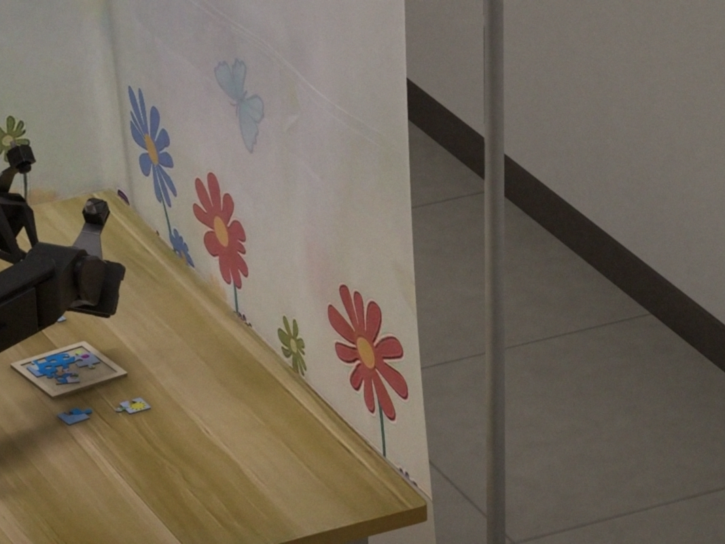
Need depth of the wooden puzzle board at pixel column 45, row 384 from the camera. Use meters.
about 4.45 metres

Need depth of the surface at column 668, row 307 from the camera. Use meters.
about 6.18 metres

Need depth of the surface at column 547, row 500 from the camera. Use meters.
about 5.66 metres

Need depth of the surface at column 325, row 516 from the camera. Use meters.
about 4.14 metres

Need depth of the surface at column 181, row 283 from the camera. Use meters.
about 4.71 metres

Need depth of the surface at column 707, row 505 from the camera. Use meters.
about 5.63 metres

